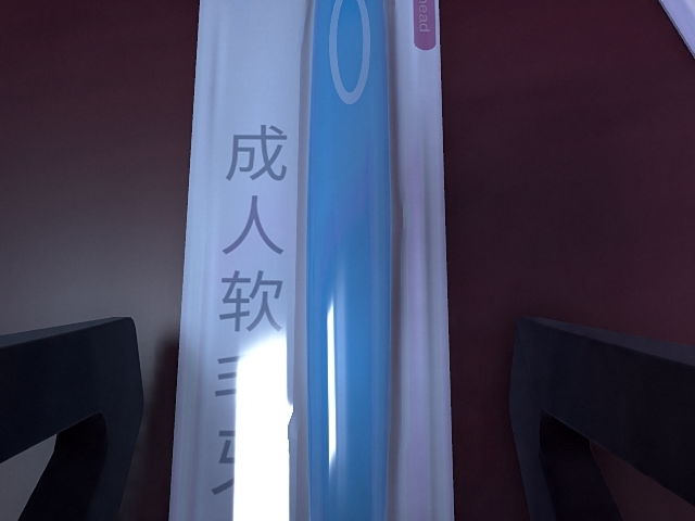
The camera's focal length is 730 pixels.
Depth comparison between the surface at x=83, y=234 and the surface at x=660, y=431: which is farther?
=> The surface at x=83, y=234
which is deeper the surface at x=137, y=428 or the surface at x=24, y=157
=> The surface at x=24, y=157
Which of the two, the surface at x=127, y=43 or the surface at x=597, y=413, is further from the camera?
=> The surface at x=127, y=43
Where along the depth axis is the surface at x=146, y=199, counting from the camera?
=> 0.12 m
